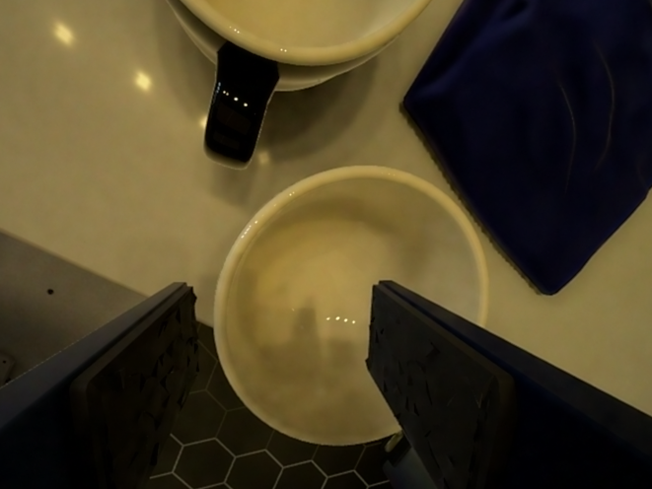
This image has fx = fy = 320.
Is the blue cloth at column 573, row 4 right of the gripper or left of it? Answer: right
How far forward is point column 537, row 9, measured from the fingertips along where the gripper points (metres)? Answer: 0.094 metres
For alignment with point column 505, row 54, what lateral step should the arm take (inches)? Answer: right: 4.4 inches
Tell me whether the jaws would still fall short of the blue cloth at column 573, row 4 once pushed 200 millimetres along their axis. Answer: no
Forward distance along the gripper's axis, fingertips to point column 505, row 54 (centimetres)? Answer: 9.4 centimetres
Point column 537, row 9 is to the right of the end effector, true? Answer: yes
